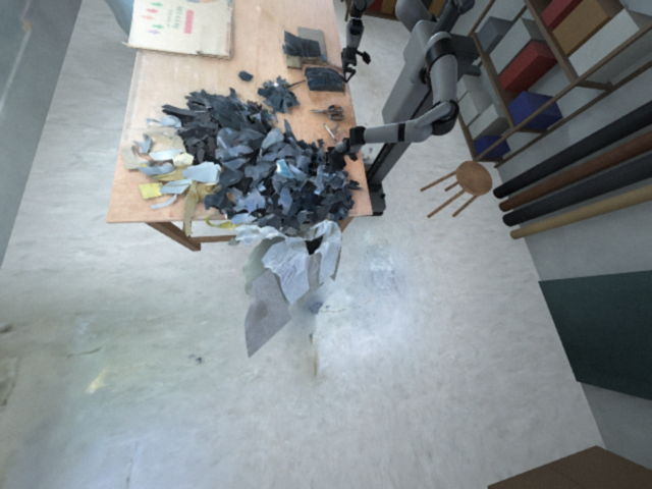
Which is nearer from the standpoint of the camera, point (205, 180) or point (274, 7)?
point (205, 180)

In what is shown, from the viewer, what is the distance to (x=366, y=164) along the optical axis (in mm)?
1867

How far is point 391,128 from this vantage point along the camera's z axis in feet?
2.341

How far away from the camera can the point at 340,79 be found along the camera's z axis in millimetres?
1355

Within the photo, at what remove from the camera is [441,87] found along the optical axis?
667 mm

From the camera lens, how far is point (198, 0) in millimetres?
1354

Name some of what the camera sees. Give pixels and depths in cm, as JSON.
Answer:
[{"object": "flat cardboard sheet", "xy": [197, 36], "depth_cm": 125.4}, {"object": "grey crumpled sheet", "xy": [274, 276], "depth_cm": 94.4}]

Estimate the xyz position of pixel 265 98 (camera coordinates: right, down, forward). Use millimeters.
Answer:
(-361, -871, 1228)

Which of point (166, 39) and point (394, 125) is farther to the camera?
point (166, 39)

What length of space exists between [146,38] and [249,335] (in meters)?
1.748

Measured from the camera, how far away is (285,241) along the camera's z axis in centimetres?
93.7

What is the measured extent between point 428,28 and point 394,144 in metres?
0.540

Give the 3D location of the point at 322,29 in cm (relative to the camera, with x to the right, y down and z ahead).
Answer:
(-2.6, -157.0, 150.1)

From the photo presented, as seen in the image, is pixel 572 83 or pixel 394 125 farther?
pixel 572 83

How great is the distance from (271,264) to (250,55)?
4.483 ft

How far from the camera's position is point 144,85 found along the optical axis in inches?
43.49

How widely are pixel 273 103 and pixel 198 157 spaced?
551 millimetres

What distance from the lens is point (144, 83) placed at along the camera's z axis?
1.108 metres
